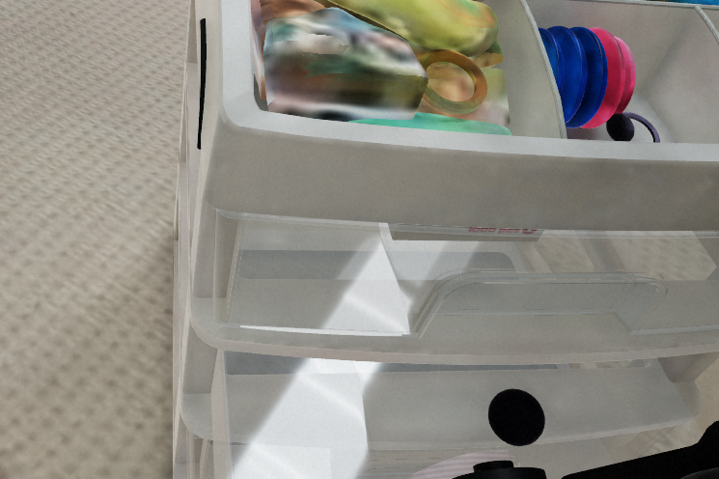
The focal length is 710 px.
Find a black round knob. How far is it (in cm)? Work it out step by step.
Pixel: (523, 419)
Edge pixels: (497, 436), (535, 398)
Size in pixels = sqrt((535 - 497)^2 + (436 - 398)^2) = 54 px
True size ≈ 2.0 cm
Distance from the camera = focal length * true size / size in pixels = 710 * 2.0 / 54 = 26.3 cm
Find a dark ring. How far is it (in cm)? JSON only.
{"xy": [626, 129], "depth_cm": 20.2}
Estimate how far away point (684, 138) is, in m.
0.22
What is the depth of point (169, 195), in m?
0.43
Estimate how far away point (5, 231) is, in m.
0.40
